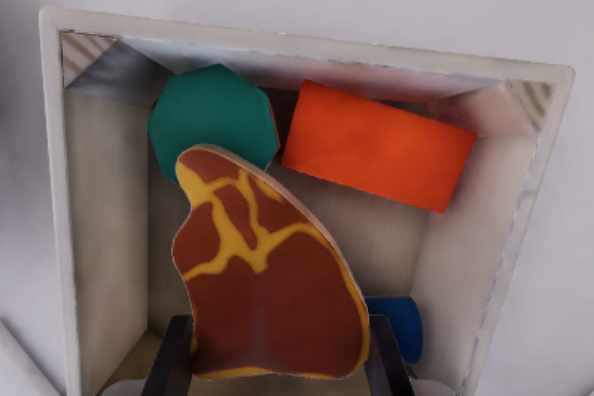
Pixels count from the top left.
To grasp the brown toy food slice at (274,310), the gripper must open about 54 mm.
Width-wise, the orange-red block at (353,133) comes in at 29 mm.
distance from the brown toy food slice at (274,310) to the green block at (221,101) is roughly 67 mm
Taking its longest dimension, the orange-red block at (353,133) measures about 60 mm.
